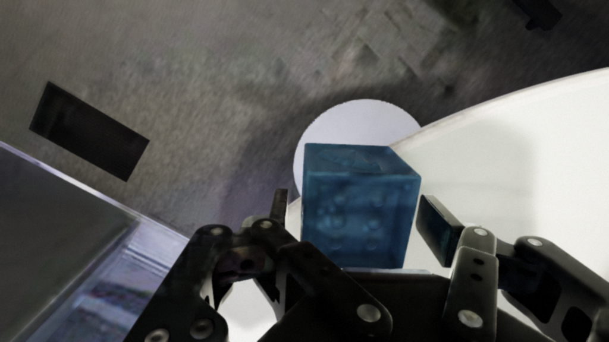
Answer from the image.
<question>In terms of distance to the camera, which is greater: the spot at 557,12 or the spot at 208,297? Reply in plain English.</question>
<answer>The spot at 557,12, it's more distant.</answer>
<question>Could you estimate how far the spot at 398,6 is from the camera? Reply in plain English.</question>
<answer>110.7 cm from the camera.</answer>
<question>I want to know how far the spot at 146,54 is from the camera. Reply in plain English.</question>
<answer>Looks like 115.1 cm.</answer>
